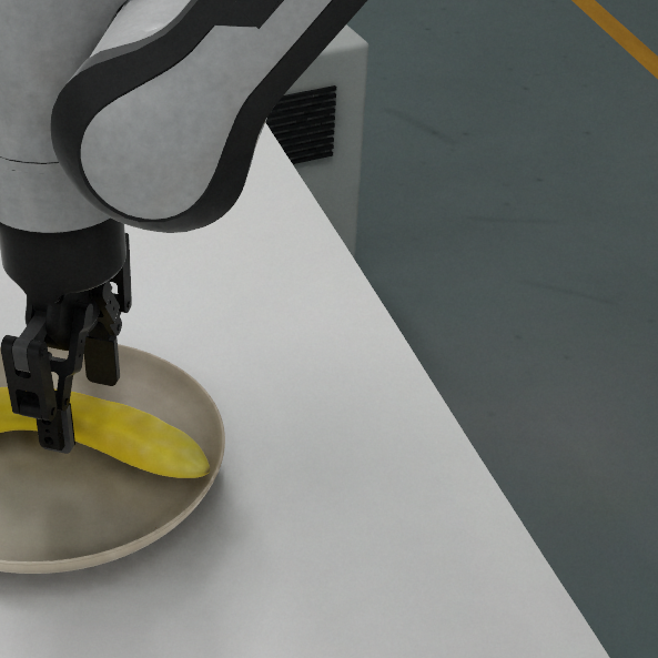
The camera sees the yellow banana @ (131, 433) at a depth of 97.7 cm.
Relative to the camera, the spot at (415, 512) sits at a depth of 98.0 cm.
From the spot at (415, 512) to the yellow banana @ (131, 433) it is 19.0 cm.
The 3D distance between the spot at (250, 628) and the spot at (628, 302) comes to 182.1 cm.
In the depth comparison of the spot at (564, 527) and the spot at (250, 628), the closer one is the spot at (250, 628).
Depth-wise, of the spot at (174, 458) and the spot at (628, 302), the nearer is the spot at (174, 458).
The estimated depth of the spot at (140, 334) from the camera is 112.4 cm.
As the crow flies, the spot at (564, 527) to the spot at (174, 458) is 127.3 cm.
